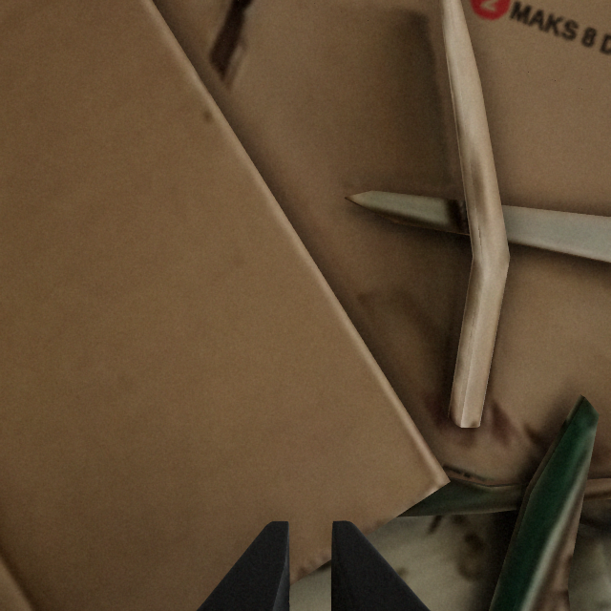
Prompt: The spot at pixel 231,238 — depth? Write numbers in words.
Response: five inches

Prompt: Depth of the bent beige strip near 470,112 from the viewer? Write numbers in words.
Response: four inches

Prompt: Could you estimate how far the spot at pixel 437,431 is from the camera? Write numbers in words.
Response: five inches

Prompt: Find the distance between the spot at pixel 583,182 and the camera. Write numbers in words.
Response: five inches

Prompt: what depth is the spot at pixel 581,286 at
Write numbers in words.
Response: five inches

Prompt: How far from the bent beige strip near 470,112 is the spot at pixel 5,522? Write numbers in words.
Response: five inches

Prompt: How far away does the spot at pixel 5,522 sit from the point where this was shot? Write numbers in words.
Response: five inches

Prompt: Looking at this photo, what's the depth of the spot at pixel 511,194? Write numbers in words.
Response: five inches

